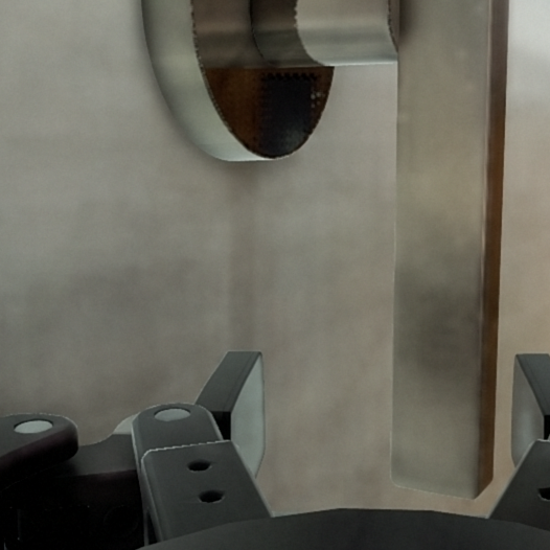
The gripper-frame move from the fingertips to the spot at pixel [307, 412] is 2.4 cm left, 3.1 cm down and 7.3 cm forward.
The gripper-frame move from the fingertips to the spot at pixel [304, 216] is 2.4 cm left, 2.6 cm up and 7.6 cm forward.
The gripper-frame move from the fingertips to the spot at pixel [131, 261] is 5.3 cm left, 2.7 cm up and 0.6 cm forward.
